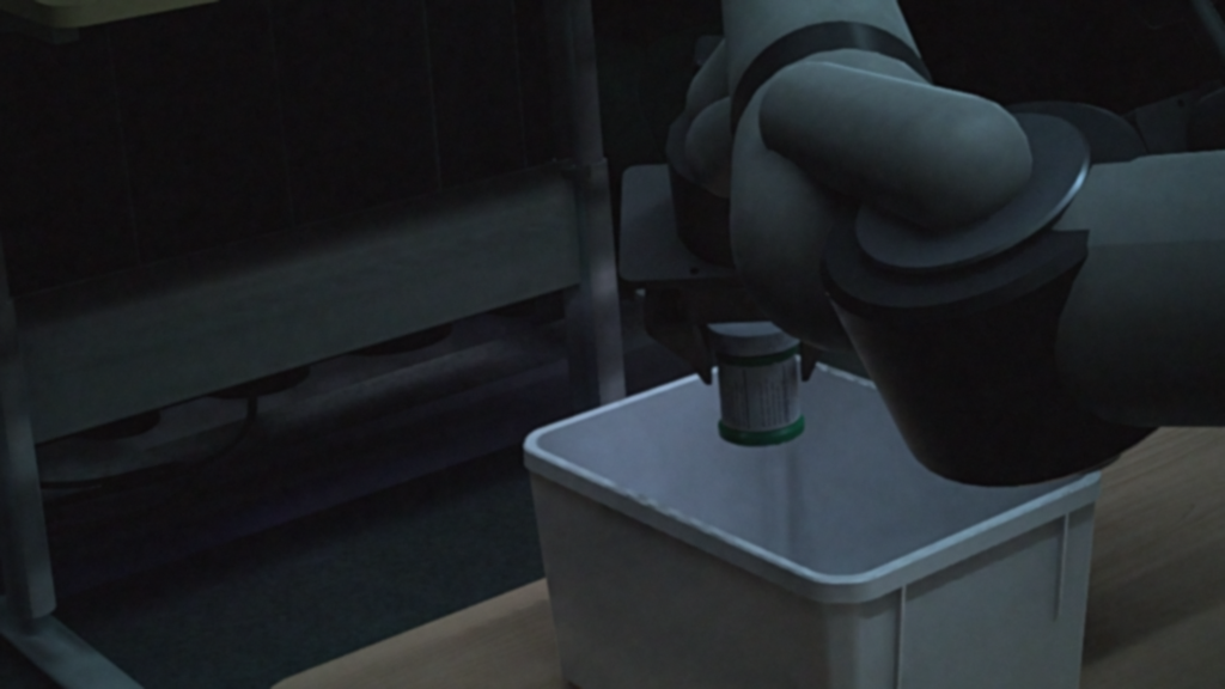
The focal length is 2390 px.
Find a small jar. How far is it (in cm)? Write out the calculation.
Location: (755, 400)
Edges: (756, 355), (762, 447)
Apparent size = √((762 − 756)² + (447 − 355)²) = 92 px
True size ≈ 4.2 cm
Depth = focal length × true size ÷ apparent size = 2390 × 4.2 ÷ 92 = 109.1 cm
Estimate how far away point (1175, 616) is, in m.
1.232
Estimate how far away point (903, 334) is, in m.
0.588
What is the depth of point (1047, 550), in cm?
107.7
